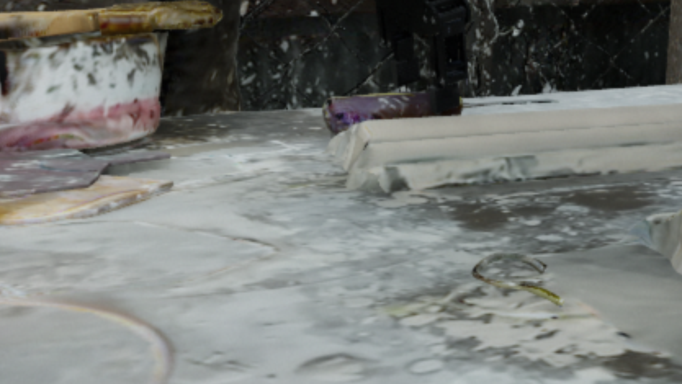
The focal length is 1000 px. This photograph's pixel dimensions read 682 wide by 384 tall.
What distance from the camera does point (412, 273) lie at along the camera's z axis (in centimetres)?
37.1

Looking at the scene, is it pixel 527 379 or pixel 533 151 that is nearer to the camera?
pixel 527 379

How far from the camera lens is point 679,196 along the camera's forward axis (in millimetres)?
472

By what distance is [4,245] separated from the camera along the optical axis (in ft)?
1.388

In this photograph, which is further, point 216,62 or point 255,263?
point 216,62

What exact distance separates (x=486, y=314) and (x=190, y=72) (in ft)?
1.579

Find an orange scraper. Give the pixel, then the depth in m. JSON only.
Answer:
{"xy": [115, 192], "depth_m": 0.499}

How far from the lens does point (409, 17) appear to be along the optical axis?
631 mm

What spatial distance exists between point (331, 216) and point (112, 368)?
17.7 cm

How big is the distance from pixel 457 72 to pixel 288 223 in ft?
0.742

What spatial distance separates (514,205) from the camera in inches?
18.44

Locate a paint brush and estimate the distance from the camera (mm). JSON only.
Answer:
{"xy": [183, 13], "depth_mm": 642}

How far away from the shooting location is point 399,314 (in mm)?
328

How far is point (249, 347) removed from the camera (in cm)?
30.6

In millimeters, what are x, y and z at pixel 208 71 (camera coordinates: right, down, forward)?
(-100, -91, 765)

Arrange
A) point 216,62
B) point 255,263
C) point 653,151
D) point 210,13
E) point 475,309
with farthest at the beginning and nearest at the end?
point 216,62 → point 210,13 → point 653,151 → point 255,263 → point 475,309

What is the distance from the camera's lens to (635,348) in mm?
292

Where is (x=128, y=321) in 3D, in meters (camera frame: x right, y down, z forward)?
(-0.069, 0.042, 0.332)

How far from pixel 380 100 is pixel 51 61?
7.94 inches
